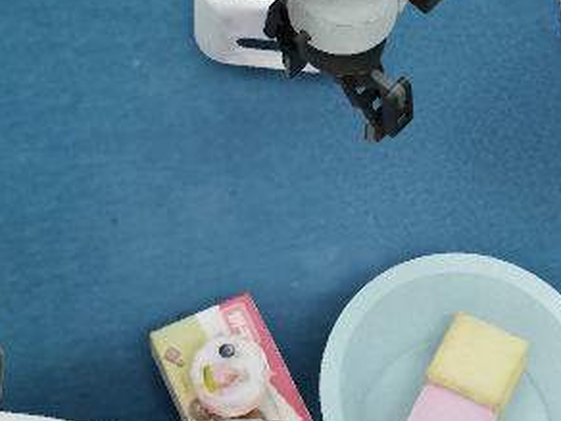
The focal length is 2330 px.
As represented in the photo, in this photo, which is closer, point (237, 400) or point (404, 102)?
point (404, 102)

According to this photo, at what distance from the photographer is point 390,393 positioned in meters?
2.150

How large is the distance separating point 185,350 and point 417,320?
21.6 cm

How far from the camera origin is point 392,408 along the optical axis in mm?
2143

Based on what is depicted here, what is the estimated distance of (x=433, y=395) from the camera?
6.796ft

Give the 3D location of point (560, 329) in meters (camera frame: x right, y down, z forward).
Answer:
(0.250, 0.107, 2.082)

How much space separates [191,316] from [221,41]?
300mm

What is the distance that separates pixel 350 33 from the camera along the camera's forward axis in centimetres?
180.8

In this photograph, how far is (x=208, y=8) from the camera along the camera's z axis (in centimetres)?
225.3

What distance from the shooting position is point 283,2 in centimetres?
192.6

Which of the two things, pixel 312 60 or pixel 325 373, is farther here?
pixel 325 373

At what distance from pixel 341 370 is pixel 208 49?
0.406m

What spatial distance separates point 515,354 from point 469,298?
78 mm

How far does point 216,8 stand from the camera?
7.365 ft

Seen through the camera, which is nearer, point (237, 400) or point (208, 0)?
point (237, 400)

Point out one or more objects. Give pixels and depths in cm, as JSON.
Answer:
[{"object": "round toy cake", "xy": [241, 368], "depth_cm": 207.3}, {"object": "yellow cube", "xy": [460, 360], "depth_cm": 208.5}]

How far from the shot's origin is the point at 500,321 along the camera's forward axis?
2.144m

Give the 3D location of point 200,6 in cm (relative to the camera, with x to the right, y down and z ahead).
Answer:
(-7.7, -19.8, 226.5)
